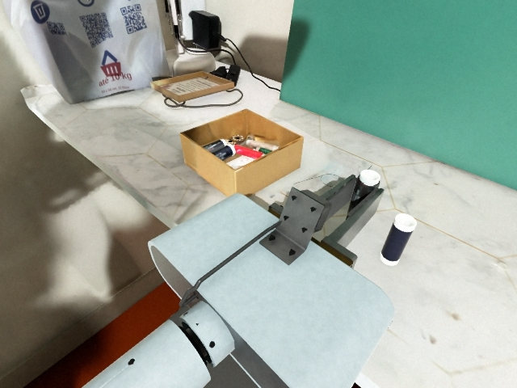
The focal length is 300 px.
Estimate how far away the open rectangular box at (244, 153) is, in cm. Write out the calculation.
True size ≈ 15.4 cm
Edge pixels: (195, 171), (298, 134)
Size in the image = sqrt((298 - 195)^2 + (171 - 134)^2) = 109 px
Distance from the camera = focal length * true size / size in the image = 300 * 15.4 / 109 = 42.4 cm
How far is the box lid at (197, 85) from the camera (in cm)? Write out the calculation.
True size ≈ 14.4 cm
Edge pixels: (161, 93), (226, 79)
Size in the image = sqrt((226 - 161)^2 + (93 - 79)^2) = 66 px
Distance from the camera = focal length * true size / size in the image = 300 * 14.4 / 66 = 65.5 cm
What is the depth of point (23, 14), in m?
0.493
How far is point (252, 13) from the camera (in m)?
0.677
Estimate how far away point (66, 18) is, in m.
0.489
